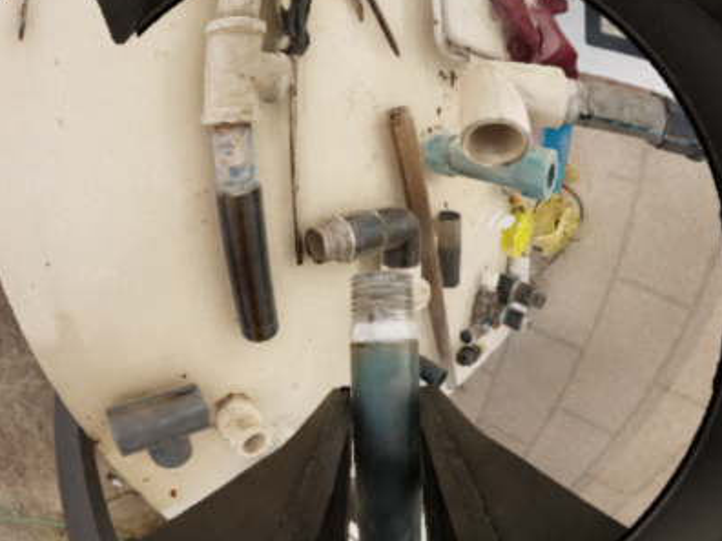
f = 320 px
Input: How far into the scene is the cream elbow fitting near (491, 102), counting from the camera? Use millimetres.
Output: Close to 94 millimeters.
Input: The cream elbow fitting near (491, 102) and the dark grey tee fitting near (168, 445): distance? Use millimetres.
Output: About 245 millimeters apart.
Input: Calculate the distance from the long rusty pipe near (403, 137) to the black elbow pipe near (383, 224). Use millimetres.
Output: 72 millimeters
Input: depth of the black elbow pipe near (383, 224)
Use millimetres.
Output: About 233 millimeters.
Input: From where this photo was taken, how far away is the dark grey tee fitting near (168, 445)? Use millimetres.
Output: About 159 millimeters from the camera.
Input: How far do you reckon the spot at pixel (203, 317) is from the tee pipe assembly near (256, 71)? Use millimetres.
Output: Straight line: 149 millimeters.
Input: How far away does the long rusty pipe near (403, 137) sit from the point where this was shot? Use millimetres.
Output: Estimated at 235 millimeters.
Input: What is the distance between the camera and the spot at pixel (666, 434)? Use millimetres.
Output: About 476 millimeters from the camera.
